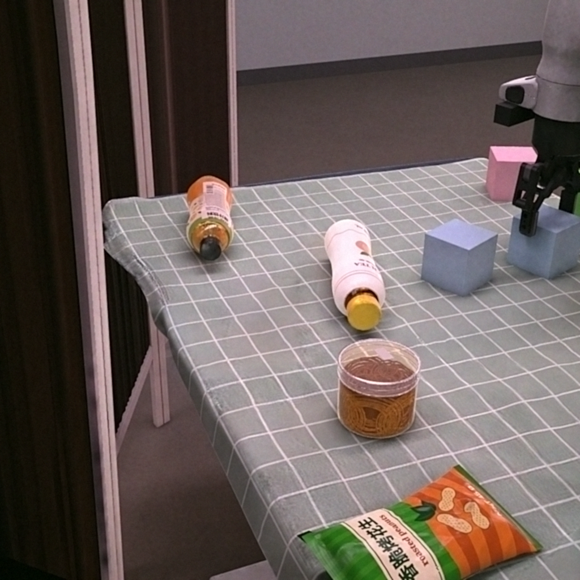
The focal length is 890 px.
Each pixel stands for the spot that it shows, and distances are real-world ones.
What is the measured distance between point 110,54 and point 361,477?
1020mm

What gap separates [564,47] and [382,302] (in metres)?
0.38

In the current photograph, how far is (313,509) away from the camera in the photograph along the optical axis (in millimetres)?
812

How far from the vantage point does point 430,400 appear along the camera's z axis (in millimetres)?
963

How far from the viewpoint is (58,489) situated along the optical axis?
1.740 feet

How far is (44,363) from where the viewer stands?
0.49m

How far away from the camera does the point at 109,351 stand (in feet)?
2.15

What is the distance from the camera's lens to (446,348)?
105.9 cm

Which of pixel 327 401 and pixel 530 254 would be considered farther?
pixel 530 254

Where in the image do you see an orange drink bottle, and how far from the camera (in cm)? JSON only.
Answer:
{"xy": [208, 191], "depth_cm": 131.0}

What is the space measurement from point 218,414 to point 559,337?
434mm

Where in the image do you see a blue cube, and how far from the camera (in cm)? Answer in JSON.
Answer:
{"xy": [453, 269], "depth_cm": 116.3}

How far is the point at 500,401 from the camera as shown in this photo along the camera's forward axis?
3.152 ft

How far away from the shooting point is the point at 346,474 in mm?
853

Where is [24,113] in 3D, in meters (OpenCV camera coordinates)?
(-0.130, -0.086, 0.435)

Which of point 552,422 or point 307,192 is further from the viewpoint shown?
point 307,192

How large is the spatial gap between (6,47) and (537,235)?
0.92 m

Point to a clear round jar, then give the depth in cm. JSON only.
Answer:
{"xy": [379, 422], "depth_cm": 89.4}

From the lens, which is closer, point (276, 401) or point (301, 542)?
point (301, 542)

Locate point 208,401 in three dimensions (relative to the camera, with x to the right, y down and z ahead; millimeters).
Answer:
(-88, 121, 969)

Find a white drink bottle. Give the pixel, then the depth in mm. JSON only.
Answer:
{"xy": [350, 251], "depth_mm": 1149}
